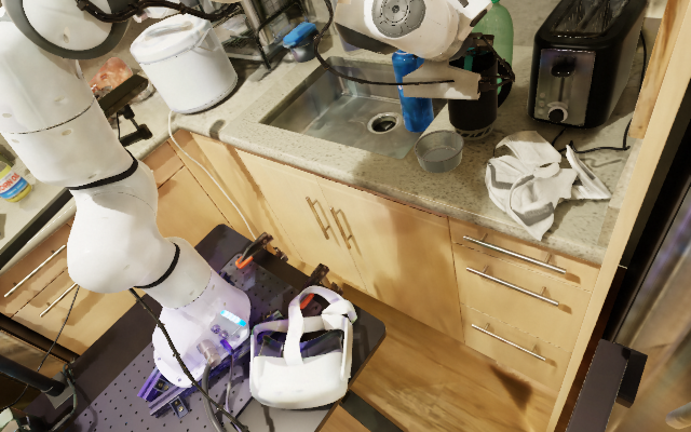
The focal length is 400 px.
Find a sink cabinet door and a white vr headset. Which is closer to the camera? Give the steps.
Sink cabinet door: pixel (405, 255), depth: about 115.2 cm
White vr headset: pixel (321, 370), depth: about 68.8 cm
Comparison: 68.8 < 115.2
Answer: white vr headset
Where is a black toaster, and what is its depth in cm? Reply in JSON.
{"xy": [596, 34], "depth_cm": 73.2}
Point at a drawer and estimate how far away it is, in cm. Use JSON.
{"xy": [485, 327], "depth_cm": 114.0}
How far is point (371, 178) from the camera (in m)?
0.93
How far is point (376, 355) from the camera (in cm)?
156.6
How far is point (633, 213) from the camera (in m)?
0.49
